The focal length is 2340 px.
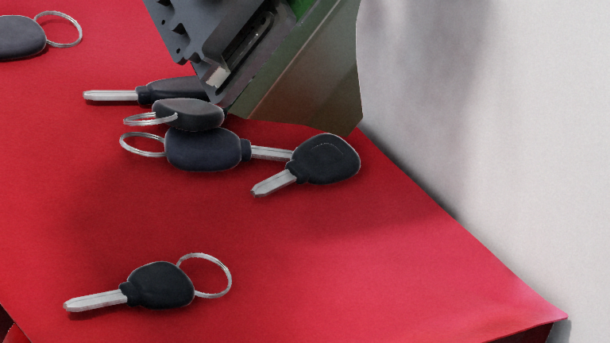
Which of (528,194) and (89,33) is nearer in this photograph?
(528,194)

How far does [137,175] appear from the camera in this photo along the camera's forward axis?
102.2 cm

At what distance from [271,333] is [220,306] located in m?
0.025

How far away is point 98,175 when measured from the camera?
1018 mm

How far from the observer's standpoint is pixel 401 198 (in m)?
1.032

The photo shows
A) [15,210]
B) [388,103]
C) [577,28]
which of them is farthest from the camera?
[388,103]

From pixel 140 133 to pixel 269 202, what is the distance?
70mm

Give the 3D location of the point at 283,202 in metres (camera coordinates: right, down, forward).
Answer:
(-0.009, 0.013, 1.021)

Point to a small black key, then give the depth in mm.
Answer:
(152, 281), 949 mm

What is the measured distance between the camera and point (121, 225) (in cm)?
99.0

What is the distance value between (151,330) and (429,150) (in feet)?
0.561

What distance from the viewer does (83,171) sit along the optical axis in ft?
3.343

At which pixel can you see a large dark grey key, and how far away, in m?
(17,33), 1.089 m

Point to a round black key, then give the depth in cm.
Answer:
[330,167], 103.6 cm

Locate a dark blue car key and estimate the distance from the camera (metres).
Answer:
(212, 152), 1.032 metres

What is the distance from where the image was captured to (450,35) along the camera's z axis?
1.003 m

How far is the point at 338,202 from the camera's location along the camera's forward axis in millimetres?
1026

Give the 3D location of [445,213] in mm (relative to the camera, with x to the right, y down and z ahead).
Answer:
(61, 19, 1023)

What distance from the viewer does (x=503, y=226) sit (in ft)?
3.281

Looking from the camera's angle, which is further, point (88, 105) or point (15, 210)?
point (88, 105)

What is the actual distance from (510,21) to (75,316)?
0.216 metres
